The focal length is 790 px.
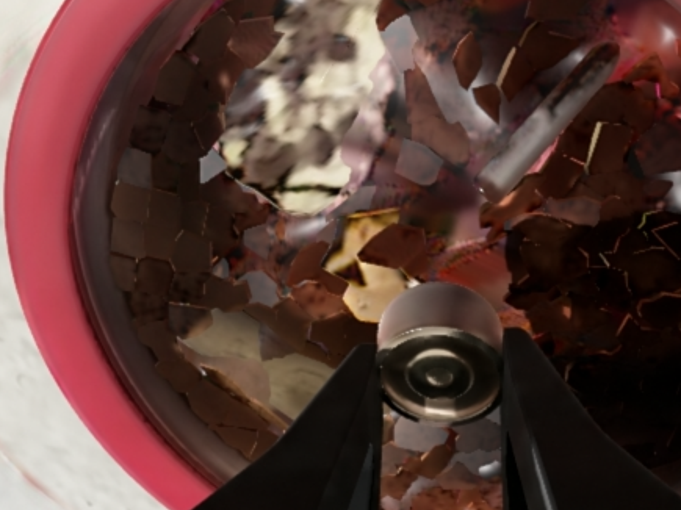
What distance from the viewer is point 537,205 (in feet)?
0.476

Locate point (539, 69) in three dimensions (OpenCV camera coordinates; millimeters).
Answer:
(38, -35, 143)

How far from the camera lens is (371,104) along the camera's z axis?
0.514 feet

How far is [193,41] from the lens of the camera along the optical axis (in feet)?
0.457

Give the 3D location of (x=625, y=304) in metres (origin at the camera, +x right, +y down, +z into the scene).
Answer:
(0.056, 0.011, 0.149)

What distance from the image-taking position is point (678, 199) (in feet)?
0.475

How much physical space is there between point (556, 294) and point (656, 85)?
1.83 inches

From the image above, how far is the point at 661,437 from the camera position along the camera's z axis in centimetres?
16.9

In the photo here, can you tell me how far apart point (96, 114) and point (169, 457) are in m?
0.081

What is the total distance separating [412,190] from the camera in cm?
15.9

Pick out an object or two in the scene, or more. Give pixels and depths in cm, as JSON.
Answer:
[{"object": "small metallic cylinder", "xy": [417, 349], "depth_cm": 10.9}]

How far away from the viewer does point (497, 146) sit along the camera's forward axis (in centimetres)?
14.7

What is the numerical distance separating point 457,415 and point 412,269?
0.189 feet

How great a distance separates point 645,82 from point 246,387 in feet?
0.362

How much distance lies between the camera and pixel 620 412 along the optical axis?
0.164m
